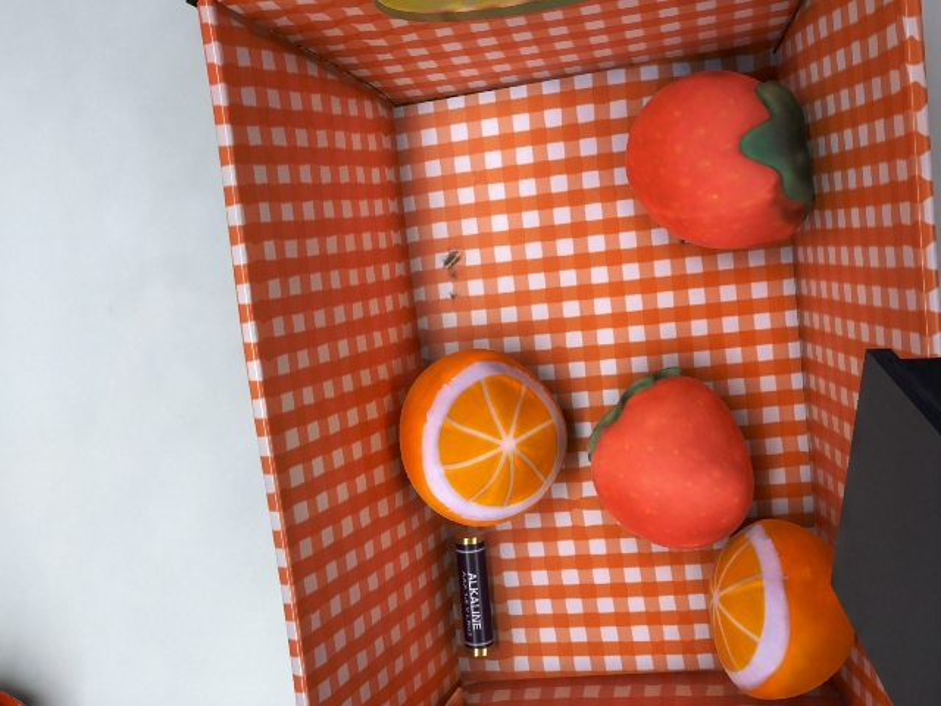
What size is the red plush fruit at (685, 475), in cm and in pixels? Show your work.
Actual size ≈ 5.3 cm
Opposite edges: (615, 405), (737, 527)
Size in pixels = √((737 − 615)² + (527 − 405)²) = 173 px
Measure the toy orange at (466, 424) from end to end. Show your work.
Actual size ≈ 5.7 cm
Opposite edges: (418, 376), (540, 499)
Size in pixels = √((540 − 418)² + (499 − 376)²) = 173 px
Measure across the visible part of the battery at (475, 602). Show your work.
Actual size ≈ 4.5 cm
Opposite edges: (469, 531), (480, 657)
Size in pixels = √((480 − 469)² + (657 − 531)²) = 126 px
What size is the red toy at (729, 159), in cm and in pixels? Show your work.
Actual size ≈ 5.4 cm
Opposite edges: (625, 159), (810, 159)
Size in pixels = 810 − 625 = 185 px
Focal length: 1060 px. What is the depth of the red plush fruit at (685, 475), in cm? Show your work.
Distance = focal length × actual size ÷ size in pixels = 1060 × 5.3 ÷ 173 = 32.5 cm
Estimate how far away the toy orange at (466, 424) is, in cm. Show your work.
Distance = focal length × actual size ÷ size in pixels = 1060 × 5.7 ÷ 173 = 34.9 cm
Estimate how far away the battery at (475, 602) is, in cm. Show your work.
Distance = focal length × actual size ÷ size in pixels = 1060 × 4.5 ÷ 126 = 37.9 cm
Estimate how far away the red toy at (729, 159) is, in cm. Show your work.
Distance = focal length × actual size ÷ size in pixels = 1060 × 5.4 ÷ 185 = 30.9 cm
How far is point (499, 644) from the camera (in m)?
0.383
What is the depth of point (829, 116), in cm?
29.7
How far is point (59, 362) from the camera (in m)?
0.410
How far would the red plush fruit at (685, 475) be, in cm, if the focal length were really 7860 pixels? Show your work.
Distance = focal length × actual size ÷ size in pixels = 7860 × 5.3 ÷ 173 = 240.8 cm
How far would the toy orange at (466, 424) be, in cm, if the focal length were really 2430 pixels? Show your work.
Distance = focal length × actual size ÷ size in pixels = 2430 × 5.7 ÷ 173 = 80.1 cm
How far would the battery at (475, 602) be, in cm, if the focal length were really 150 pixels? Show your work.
Distance = focal length × actual size ÷ size in pixels = 150 × 4.5 ÷ 126 = 5.4 cm
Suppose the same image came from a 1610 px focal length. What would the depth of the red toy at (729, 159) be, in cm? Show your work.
Distance = focal length × actual size ÷ size in pixels = 1610 × 5.4 ÷ 185 = 47.0 cm
